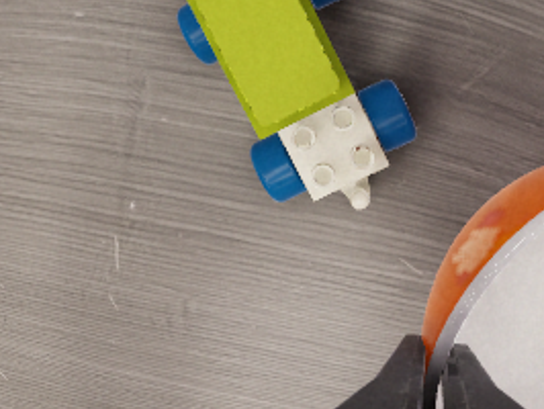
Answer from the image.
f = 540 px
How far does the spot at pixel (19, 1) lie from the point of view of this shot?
Roughly 22.9 cm.
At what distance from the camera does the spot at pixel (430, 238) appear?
I'd estimate 23.4 cm.
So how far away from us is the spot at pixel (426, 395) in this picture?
Approximately 11.8 cm.
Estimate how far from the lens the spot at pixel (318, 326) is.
Roughly 25.1 cm from the viewpoint.
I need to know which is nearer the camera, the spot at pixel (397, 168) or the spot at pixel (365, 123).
The spot at pixel (365, 123) is in front.
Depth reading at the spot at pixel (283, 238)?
About 24.2 cm.
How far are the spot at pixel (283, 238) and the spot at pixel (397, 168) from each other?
Somewhere around 5.9 cm.
